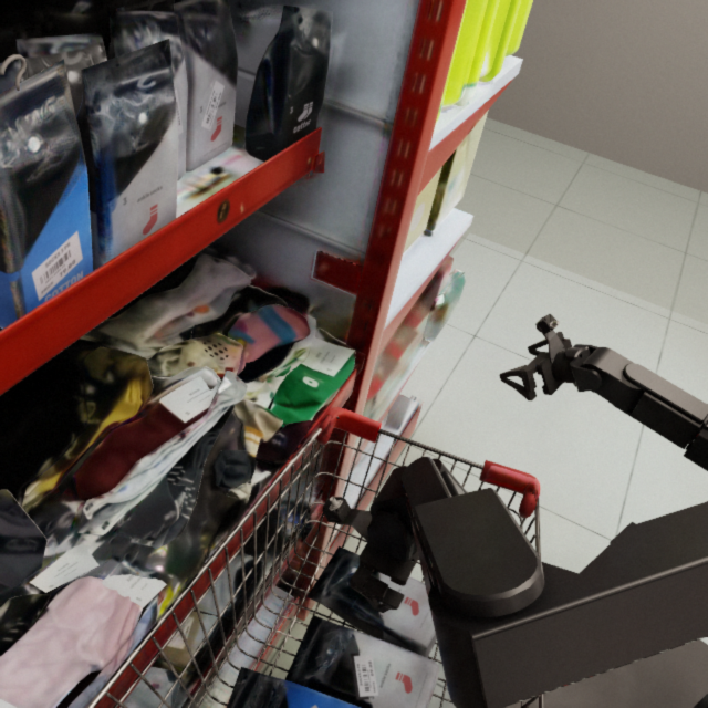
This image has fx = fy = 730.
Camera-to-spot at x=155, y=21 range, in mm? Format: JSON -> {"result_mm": 690}
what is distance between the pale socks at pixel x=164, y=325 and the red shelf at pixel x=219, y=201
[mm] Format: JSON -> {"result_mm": 309}
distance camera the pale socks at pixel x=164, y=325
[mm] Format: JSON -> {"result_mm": 998}
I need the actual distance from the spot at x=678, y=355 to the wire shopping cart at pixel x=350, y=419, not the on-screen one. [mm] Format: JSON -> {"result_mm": 1980}
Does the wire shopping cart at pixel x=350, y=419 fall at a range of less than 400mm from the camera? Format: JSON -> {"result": false}
